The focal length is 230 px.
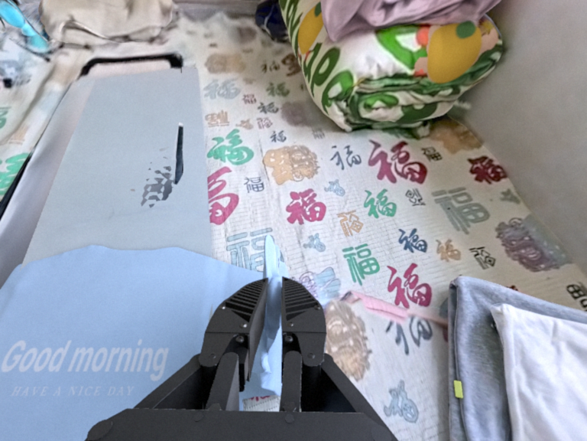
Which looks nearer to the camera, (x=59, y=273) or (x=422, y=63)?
(x=59, y=273)

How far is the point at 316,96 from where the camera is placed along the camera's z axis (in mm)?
790

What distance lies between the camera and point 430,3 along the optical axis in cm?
62.3

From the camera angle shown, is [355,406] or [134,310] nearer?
[355,406]

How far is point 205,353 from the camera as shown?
0.331 feet

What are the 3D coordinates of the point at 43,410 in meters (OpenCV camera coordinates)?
(-0.412, 0.313, 0.383)

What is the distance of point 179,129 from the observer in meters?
0.76

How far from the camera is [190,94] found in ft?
2.84

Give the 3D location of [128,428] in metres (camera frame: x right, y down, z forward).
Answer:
(-0.042, 0.053, 0.059)

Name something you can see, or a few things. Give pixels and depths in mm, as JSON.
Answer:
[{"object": "grey board", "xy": [105, 167], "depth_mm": 664}, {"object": "grey folded garment", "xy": [453, 418], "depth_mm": 404}]

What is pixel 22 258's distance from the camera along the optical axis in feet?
1.70

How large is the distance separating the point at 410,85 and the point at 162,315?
912mm

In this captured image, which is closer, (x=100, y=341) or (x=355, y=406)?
(x=355, y=406)

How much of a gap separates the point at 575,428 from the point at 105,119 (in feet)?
4.24

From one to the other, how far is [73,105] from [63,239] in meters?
0.57

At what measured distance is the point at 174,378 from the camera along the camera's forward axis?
9.1cm

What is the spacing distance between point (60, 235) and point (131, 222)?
15.5 cm

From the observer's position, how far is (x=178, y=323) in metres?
0.46
